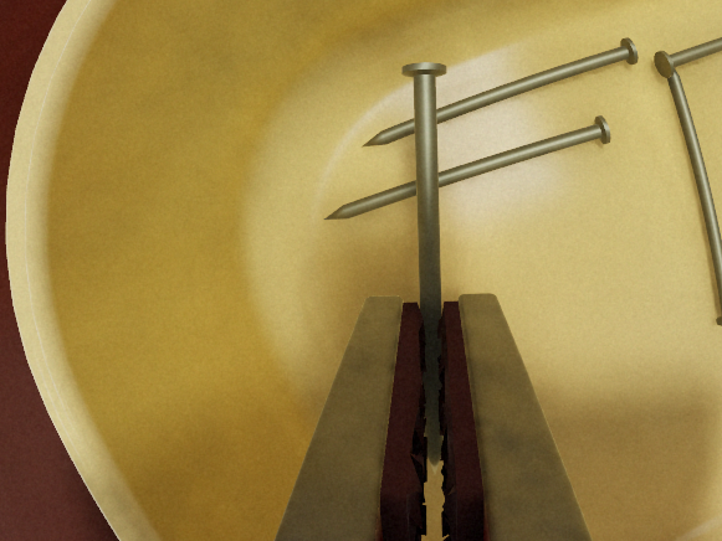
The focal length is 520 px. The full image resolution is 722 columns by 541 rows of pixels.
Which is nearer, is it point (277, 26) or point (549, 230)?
point (277, 26)

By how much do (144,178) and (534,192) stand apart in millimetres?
72

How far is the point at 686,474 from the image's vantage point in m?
0.101

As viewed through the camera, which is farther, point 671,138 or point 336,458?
point 671,138

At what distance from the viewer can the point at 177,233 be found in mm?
79

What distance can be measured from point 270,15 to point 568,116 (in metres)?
0.062

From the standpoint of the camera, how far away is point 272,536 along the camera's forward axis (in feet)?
0.247

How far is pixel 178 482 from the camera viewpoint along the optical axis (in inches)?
2.47

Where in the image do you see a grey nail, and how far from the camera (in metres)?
(686,123), 0.090 metres

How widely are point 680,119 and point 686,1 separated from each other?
0.030m

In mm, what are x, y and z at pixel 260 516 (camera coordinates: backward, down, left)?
(-75, 39, 17)

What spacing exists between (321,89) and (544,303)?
6.3cm

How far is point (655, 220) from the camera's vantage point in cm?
9.6

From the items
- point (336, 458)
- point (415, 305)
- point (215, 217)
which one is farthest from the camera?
point (215, 217)

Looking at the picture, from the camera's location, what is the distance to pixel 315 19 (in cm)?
8.1

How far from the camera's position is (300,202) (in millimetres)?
105

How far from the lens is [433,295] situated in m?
0.069

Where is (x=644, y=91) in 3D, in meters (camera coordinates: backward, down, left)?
(-0.093, -0.039, -0.059)
